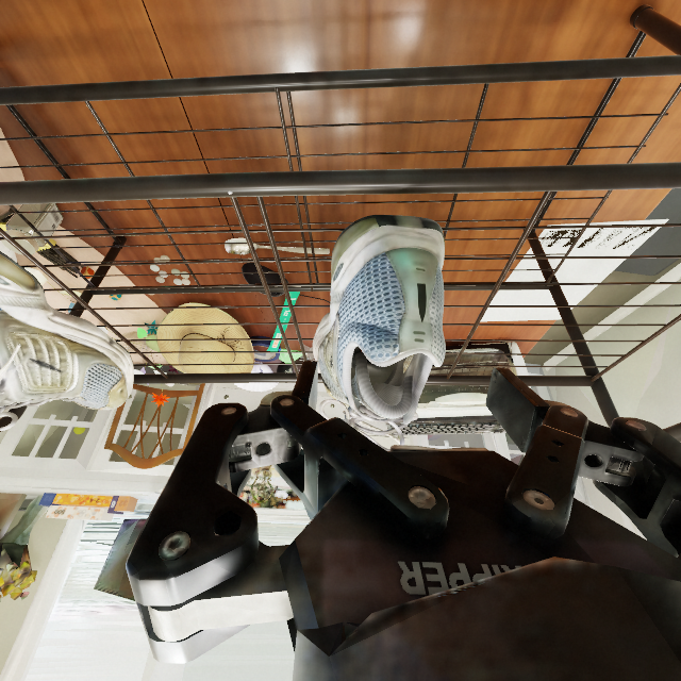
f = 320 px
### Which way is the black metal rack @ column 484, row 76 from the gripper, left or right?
right

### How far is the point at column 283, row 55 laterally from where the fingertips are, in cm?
left: 10.4

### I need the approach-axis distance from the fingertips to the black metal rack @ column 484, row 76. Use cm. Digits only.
19.8

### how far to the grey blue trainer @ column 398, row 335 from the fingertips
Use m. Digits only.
0.021

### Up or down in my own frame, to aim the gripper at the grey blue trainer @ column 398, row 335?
up

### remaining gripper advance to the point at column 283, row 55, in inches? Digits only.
13.3

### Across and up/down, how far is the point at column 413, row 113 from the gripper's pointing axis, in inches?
right: 2.7, then up: 8.7

